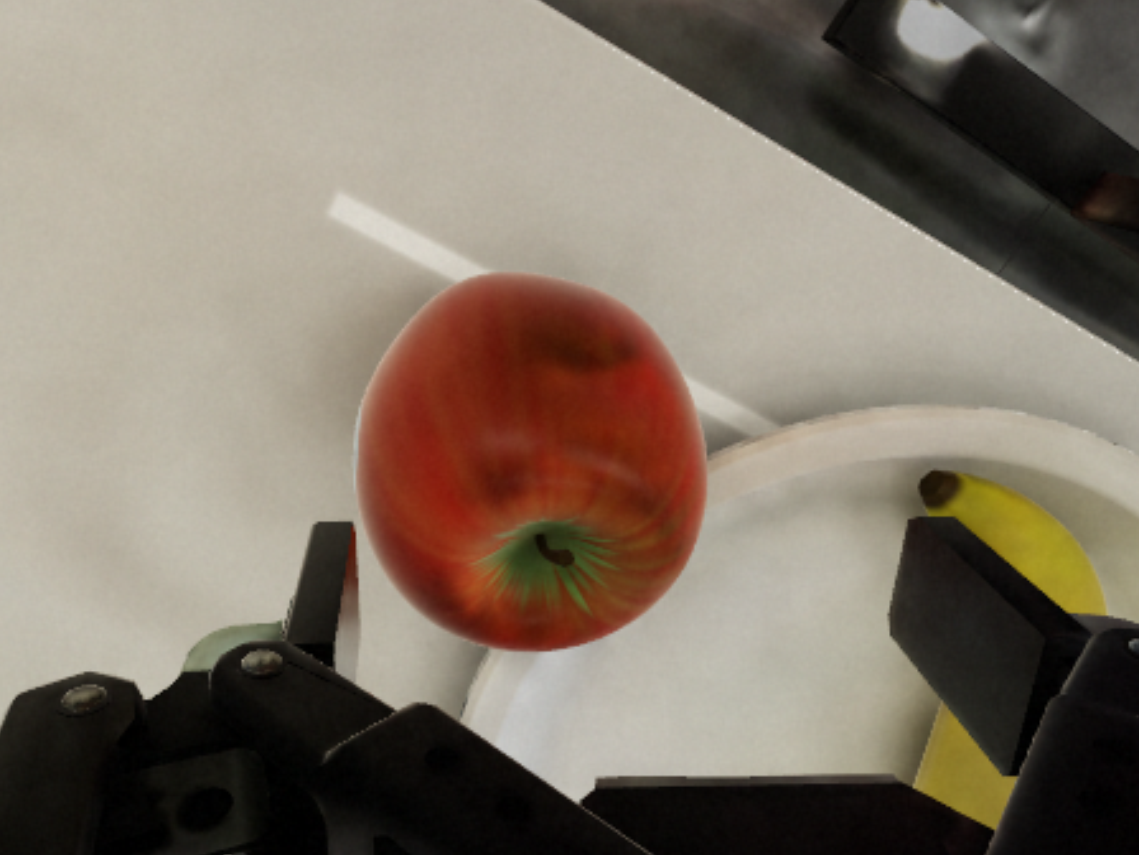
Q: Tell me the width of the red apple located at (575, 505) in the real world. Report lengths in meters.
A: Probably around 0.066 m.
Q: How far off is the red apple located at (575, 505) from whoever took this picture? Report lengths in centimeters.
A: Roughly 17.2 cm from the viewpoint.
